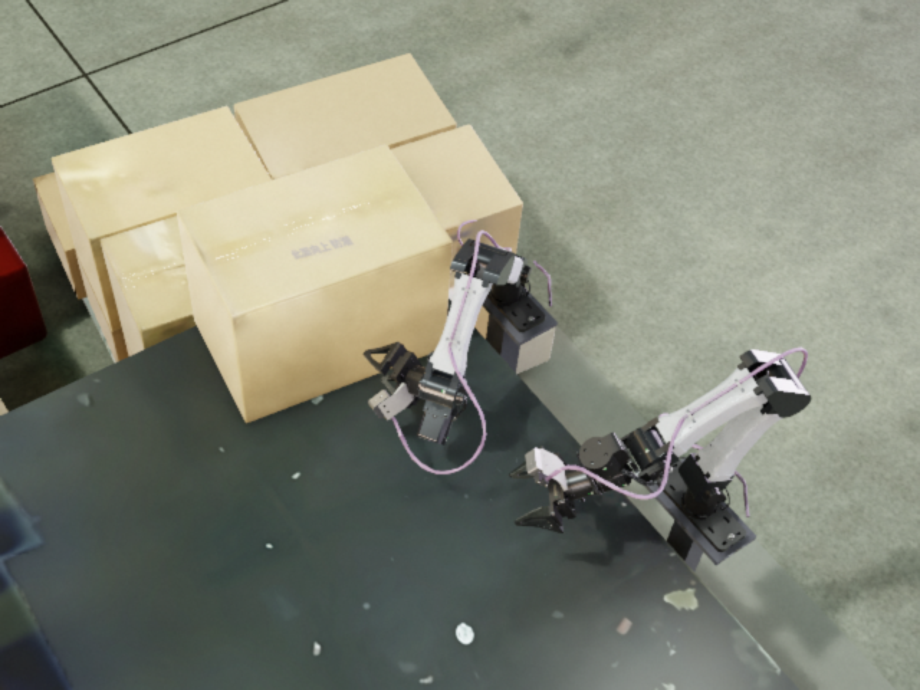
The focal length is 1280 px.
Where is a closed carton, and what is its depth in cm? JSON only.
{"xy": [344, 239], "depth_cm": 241.5}
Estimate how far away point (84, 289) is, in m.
3.44
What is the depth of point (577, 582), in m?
2.38
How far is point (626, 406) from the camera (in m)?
3.54
